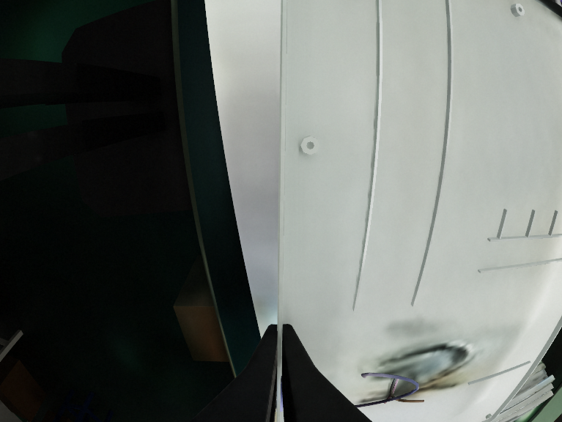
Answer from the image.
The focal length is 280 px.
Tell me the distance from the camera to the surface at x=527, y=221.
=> approximately 0.087 meters
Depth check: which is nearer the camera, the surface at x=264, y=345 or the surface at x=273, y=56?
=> the surface at x=264, y=345
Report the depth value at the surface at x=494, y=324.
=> approximately 0.105 meters
